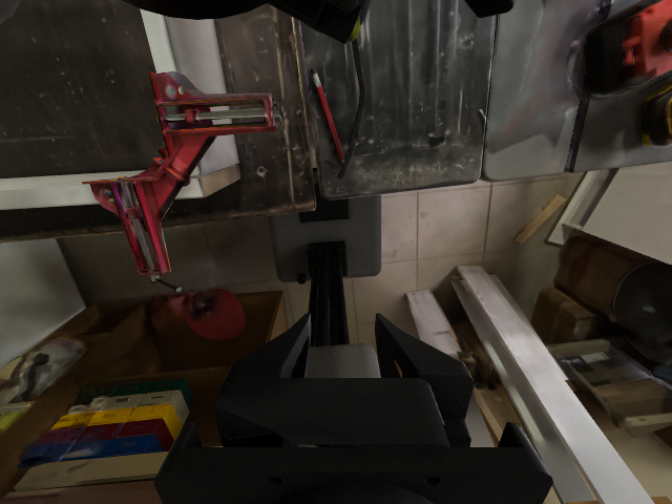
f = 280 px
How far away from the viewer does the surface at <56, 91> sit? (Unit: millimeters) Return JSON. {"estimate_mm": 342}
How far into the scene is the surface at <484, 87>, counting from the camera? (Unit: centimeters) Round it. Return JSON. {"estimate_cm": 36}
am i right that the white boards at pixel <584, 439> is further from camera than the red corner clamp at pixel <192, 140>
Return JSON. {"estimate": true}
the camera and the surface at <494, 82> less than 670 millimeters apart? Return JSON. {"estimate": true}
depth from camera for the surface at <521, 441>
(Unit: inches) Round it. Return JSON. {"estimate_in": 3}
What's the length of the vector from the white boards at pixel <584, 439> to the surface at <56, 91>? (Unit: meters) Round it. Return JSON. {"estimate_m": 1.38}
